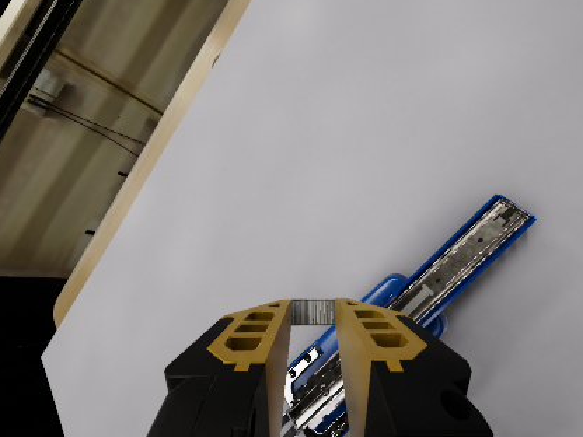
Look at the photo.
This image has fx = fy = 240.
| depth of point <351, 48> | 9.6 inches. |
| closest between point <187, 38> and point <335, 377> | Point <335, 377>. |
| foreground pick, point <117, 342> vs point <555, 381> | Point <555, 381>. |
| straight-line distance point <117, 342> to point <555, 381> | 17.3 inches. |
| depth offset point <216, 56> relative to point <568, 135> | 10.1 inches. |
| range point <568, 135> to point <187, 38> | 64.0 inches. |
